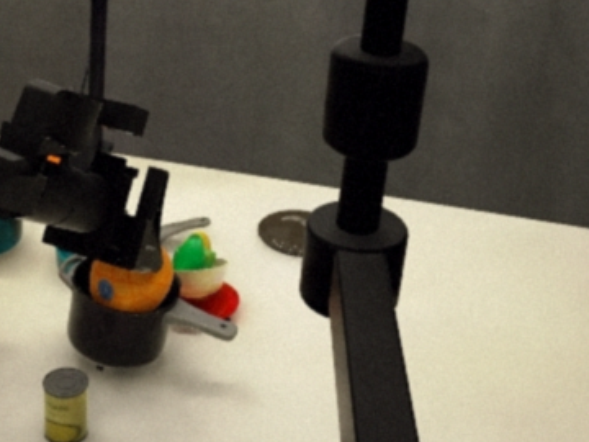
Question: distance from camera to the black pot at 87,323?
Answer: Approx. 109cm.

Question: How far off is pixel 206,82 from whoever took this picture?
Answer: Approx. 198cm.

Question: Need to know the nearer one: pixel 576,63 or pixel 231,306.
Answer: Pixel 231,306.

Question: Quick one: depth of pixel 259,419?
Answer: Approx. 108cm.

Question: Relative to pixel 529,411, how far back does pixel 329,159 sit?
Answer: Approx. 92cm.

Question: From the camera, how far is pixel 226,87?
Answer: Approx. 200cm.

